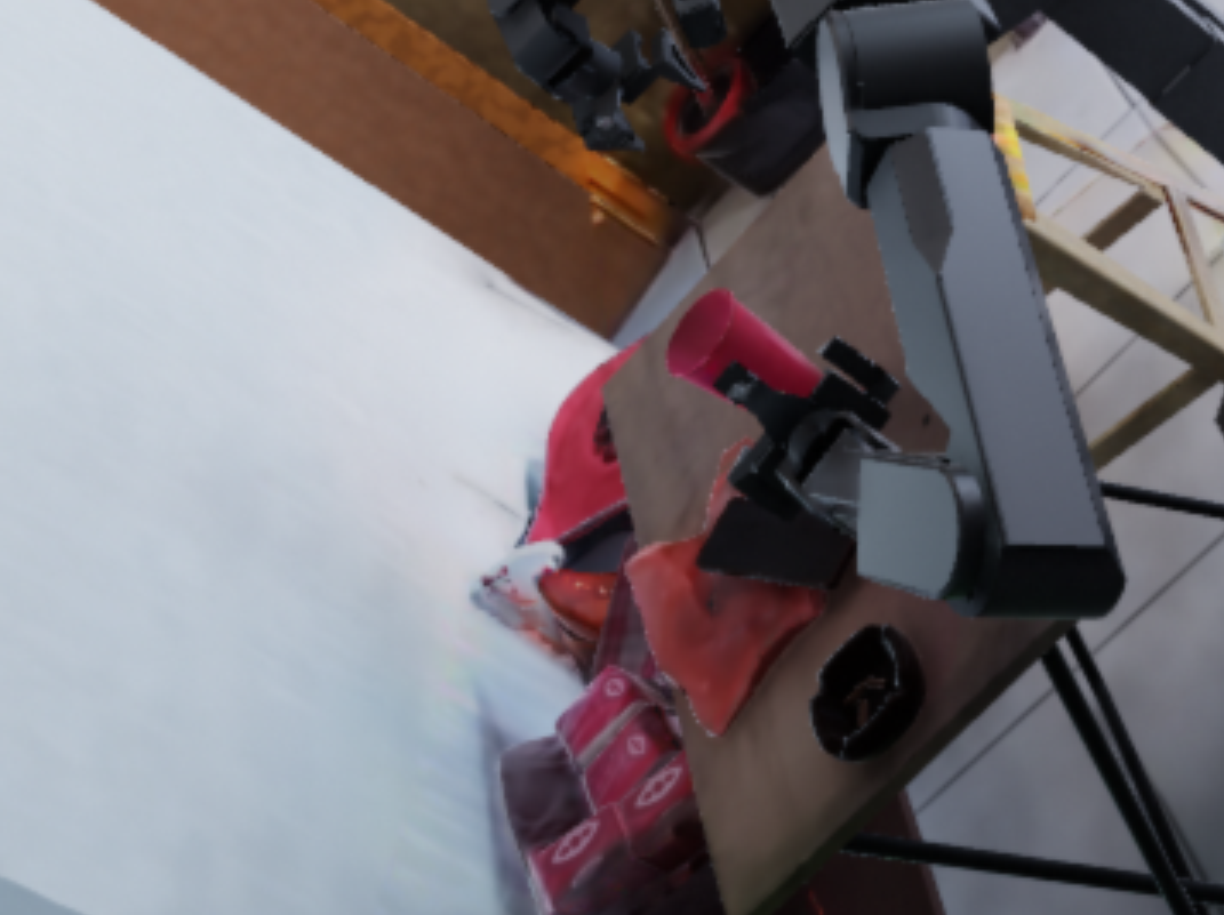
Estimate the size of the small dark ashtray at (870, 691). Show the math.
True span ≈ 10.5 cm
Edge pixels: (819, 743), (915, 647)
Span in the image = √((915 - 819)² + (743 - 647)²) = 136 px
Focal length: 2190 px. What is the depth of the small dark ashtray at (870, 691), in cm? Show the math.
Depth = focal length × true span / span in the image = 2190 × 10.5 / 136 = 169.1 cm
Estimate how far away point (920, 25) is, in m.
1.52
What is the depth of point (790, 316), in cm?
213.5
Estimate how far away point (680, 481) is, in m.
2.13
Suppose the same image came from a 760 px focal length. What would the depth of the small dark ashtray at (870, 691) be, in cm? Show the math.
Depth = focal length × true span / span in the image = 760 × 10.5 / 136 = 58.7 cm
